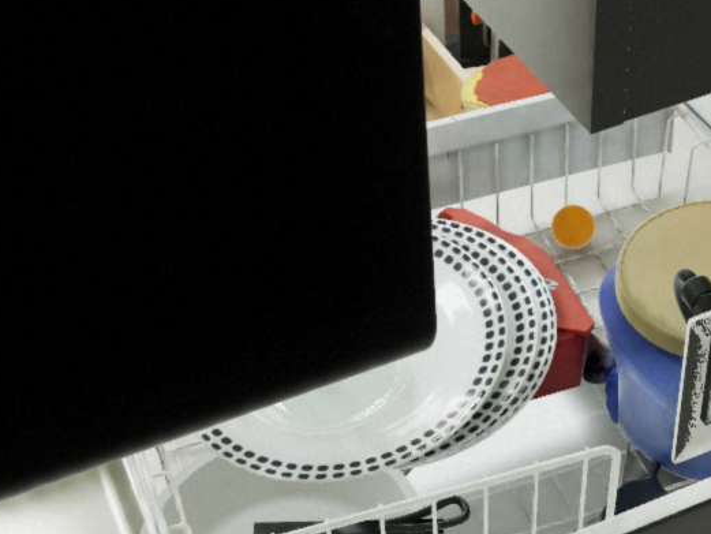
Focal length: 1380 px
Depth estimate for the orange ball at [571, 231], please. 1.243 metres.
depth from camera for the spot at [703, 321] 0.766 metres.
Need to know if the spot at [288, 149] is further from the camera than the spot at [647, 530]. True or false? False.
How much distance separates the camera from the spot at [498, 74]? 1.474 metres.
